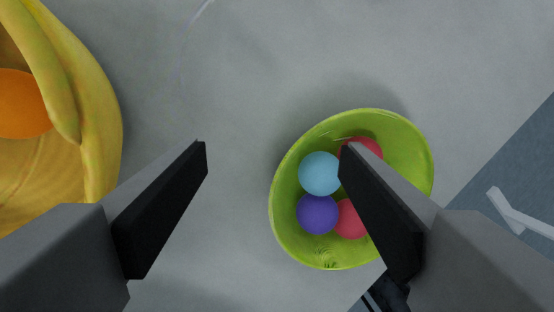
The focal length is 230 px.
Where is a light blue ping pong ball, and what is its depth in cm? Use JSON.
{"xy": [309, 175], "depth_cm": 18.9}
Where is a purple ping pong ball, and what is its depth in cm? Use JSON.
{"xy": [319, 215], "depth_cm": 19.8}
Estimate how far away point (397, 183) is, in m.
0.053
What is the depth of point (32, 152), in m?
0.161
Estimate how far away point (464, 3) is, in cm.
21.7
